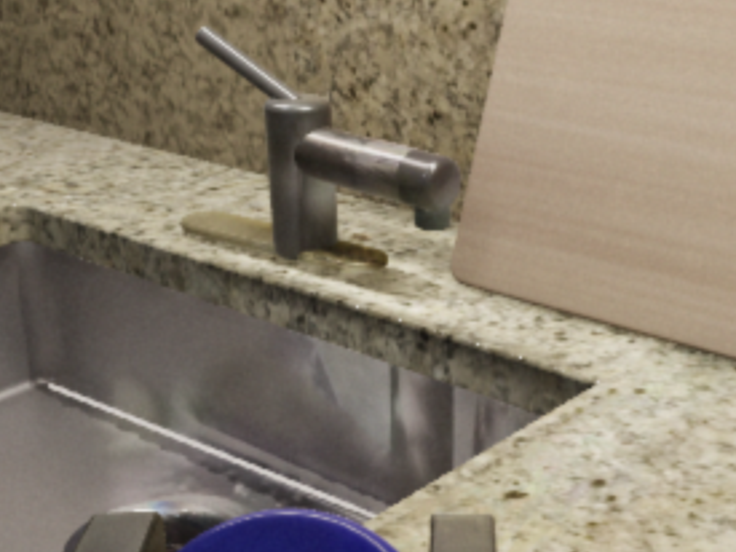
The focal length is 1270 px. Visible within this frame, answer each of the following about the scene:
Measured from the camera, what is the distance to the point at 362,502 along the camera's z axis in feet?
2.92

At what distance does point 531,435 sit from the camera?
0.64m

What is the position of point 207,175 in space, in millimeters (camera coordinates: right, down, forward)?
(-139, -86, 1122)

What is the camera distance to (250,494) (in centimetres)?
93.3

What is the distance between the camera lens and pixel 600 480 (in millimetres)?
595

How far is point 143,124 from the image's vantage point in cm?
121.5

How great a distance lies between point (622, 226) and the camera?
767mm

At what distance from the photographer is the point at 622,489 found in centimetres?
58.7

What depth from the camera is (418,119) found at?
97.7 centimetres

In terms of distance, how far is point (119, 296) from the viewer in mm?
1028

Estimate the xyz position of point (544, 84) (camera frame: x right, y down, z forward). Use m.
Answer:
(0.112, -0.121, 0.810)

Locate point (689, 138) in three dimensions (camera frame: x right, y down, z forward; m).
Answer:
(0.188, -0.080, 0.743)
